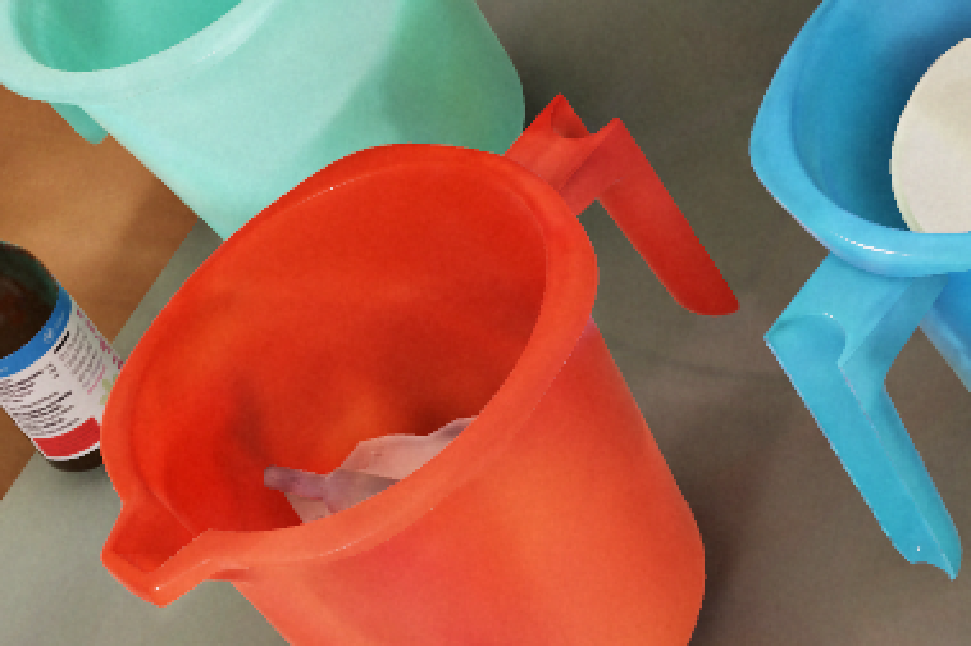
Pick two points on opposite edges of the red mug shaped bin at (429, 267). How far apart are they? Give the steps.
Real size ≈ 14.2 cm
Edge pixels: (210, 255), (704, 555)
Apparent size = √((704 - 210)² + (555 - 255)²) = 578 px
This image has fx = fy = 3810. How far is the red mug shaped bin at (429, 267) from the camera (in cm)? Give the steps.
Distance = focal length · real size / apparent size = 3810 · 14.2 / 578 = 93.6 cm
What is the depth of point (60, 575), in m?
1.086
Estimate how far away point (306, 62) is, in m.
1.023
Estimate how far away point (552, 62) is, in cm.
111.8
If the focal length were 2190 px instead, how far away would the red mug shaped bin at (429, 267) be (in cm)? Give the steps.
Distance = focal length · real size / apparent size = 2190 · 14.2 / 578 = 53.8 cm
